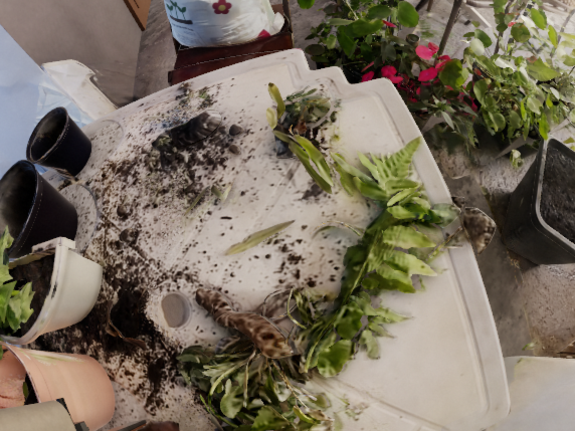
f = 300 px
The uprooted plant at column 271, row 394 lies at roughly 26 cm from the camera.
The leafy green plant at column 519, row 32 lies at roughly 56 cm from the camera.
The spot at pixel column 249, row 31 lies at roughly 79 cm from the camera.
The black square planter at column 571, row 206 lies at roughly 62 cm from the camera.
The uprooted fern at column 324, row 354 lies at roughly 27 cm from the camera.
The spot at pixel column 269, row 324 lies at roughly 29 cm from the camera.
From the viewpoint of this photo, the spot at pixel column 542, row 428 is 29 cm away.
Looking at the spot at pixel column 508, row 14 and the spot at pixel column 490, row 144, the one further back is the spot at pixel column 490, row 144.
